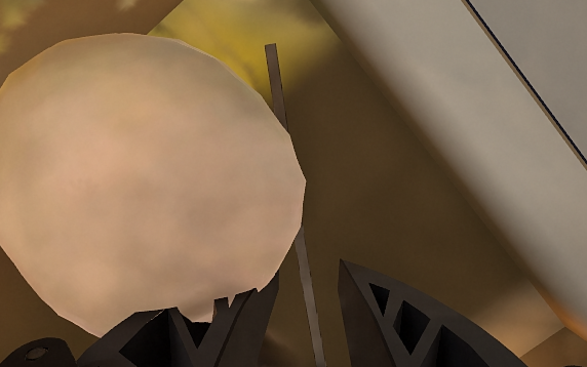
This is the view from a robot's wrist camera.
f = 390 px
Question: In this picture, how far from the camera is the thin flat strip near (x=316, y=341) in inches? Just the number.
Answer: 5.2

Question: Tell me if the spot at pixel (x=173, y=26) is beyond 9 in from the camera. True or false?
Answer: False.

Question: What depth would a depth sensor at the camera report for the spot at pixel (x=393, y=66) in inches? Just the number.
Answer: 3.8

Question: How much further away from here is the spot at pixel (x=490, y=239) than the spot at pixel (x=93, y=297) in inches? Just the number.
Answer: 2.2

Question: Is it the spot at pixel (x=51, y=169) or the spot at pixel (x=365, y=37) that's farther from the camera?
Answer: spot at pixel (x=365, y=37)

Question: Let me check the distance from the spot at pixel (x=93, y=297) to the thin flat strip near (x=316, y=341). Answer in inches. Just the number.
Answer: 3.2

Question: Would the spot at pixel (x=411, y=293) be more than 1.5 in from the camera in this shot? True or false?
Answer: True.

